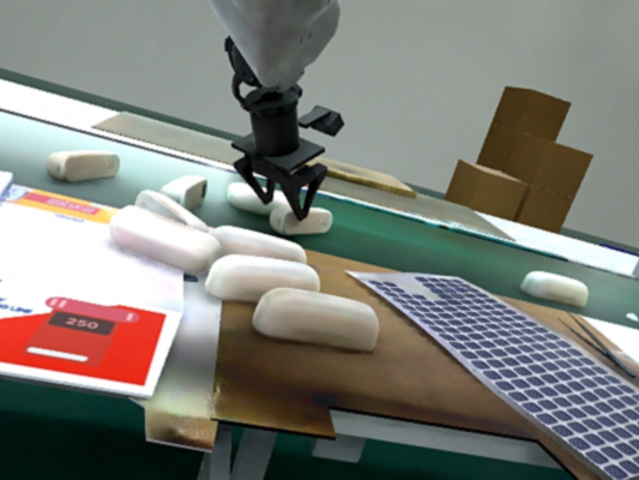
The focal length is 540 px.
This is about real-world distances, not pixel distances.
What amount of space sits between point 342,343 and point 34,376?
0.230 m

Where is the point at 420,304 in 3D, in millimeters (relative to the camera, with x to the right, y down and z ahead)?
(115, 73, 610)

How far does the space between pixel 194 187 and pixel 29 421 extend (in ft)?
3.247

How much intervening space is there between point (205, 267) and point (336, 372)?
165 millimetres

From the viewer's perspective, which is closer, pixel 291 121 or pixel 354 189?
pixel 291 121

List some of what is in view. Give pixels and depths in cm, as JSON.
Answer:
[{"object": "dark blue label sheet", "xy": [578, 421], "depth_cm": 45.4}, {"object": "white rounded block", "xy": [179, 237], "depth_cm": 49.8}, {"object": "white capsule", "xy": [291, 223], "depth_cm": 71.7}]

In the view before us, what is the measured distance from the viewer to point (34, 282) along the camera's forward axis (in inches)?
15.97

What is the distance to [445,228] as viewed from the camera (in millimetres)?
1085

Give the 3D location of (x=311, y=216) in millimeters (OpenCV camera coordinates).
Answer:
(-11, -32, 745)

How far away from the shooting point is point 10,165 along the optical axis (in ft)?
2.178

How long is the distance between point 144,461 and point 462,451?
1118 mm

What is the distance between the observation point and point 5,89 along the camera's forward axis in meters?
1.098

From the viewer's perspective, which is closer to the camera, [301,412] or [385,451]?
[301,412]

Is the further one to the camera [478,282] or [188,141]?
[188,141]

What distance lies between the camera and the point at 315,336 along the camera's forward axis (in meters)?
0.442

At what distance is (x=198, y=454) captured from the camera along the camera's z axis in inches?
54.83

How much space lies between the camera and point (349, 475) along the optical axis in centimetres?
148.0

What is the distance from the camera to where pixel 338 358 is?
43.8 cm
